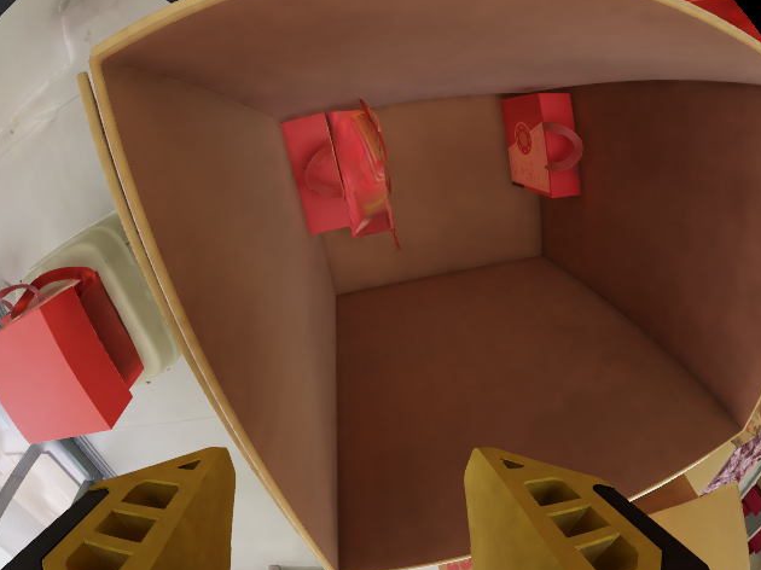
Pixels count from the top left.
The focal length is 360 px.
1. How much do I need to move up or down, in my own frame, to center the gripper on the point at <565, 52>, in centimetres? Return JSON. Use signs: + is up.
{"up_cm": 17.5}
2. Should the hand be moved left or right to match up with the point at <562, 397>? Return JSON.
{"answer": "right"}
3. What's the horizontal offset of the red gift box @ <76, 377> from the tool tip in this view, in centimetres? Return JSON. Positive means right.
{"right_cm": -25.2}
4. Lateral shift needed to align the end effector with the point at <565, 52>, in centimetres? Return JSON. Count right as positive.
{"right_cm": 15.9}
